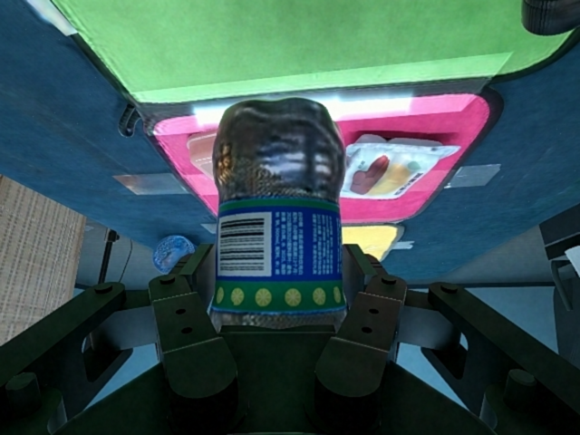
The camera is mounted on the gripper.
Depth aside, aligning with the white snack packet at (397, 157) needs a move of 4 inches right and 2 inches up.
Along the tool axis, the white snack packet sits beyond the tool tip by 6 inches.
